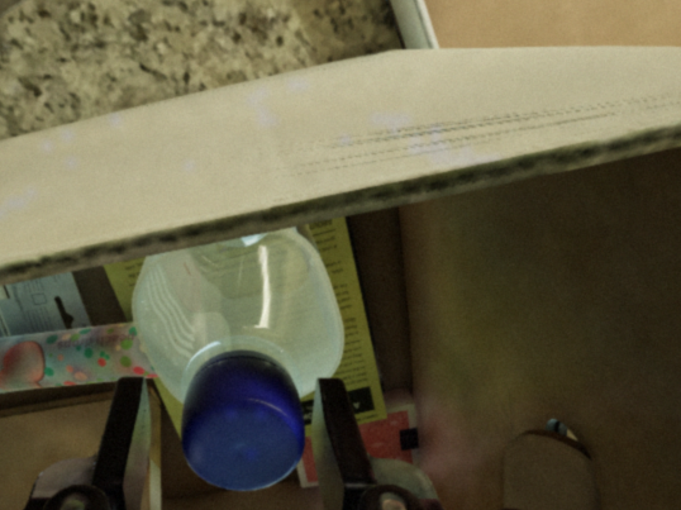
The point at (225, 460) and the point at (628, 10): which is further from the camera?
A. the point at (225, 460)
B. the point at (628, 10)
B.
Please compute the straight-line distance between the point at (628, 10) and the point at (619, 404).
A. 10in
B. 15in
C. 21in
D. 7in
A.
Is the point at (106, 15) more in the foreground than the point at (91, 480)?
A. No
B. Yes
A.
Length of the straight line joining the point at (143, 424) and the point at (667, 337)?
A. 2in
B. 4in
C. 3in
D. 7in
B.
Quick sanity check: the point at (619, 404) more than 3in out from the camera?
A. Yes
B. No
A.
In three-dimensional space, how far apart are the point at (106, 15) and the point at (225, 460)?
A. 10in
B. 6in
C. 17in
D. 3in
A.
Report the depth value at the point at (667, 337).
A. 7in
B. 5in
B.
